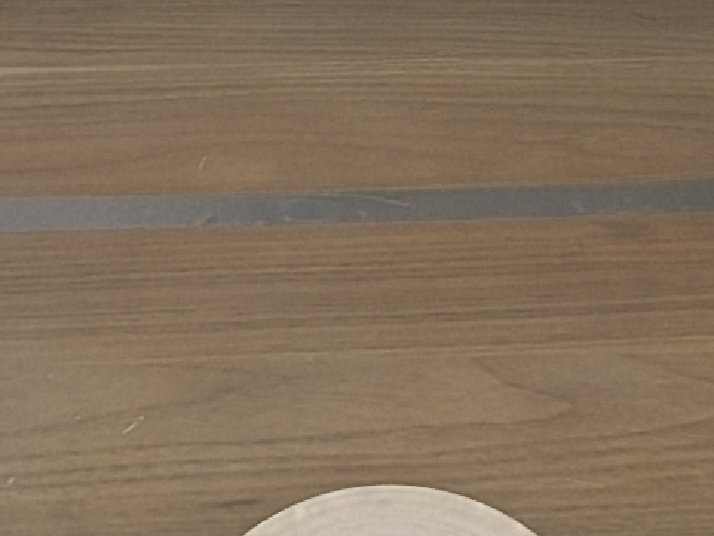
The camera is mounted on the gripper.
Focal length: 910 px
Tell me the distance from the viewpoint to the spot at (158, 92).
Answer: 43.5 cm
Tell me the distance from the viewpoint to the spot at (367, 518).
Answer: 23.7 cm
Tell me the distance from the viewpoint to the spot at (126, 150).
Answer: 40.8 cm
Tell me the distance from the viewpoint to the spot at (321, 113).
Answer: 42.3 cm
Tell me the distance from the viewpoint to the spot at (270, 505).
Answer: 29.3 cm
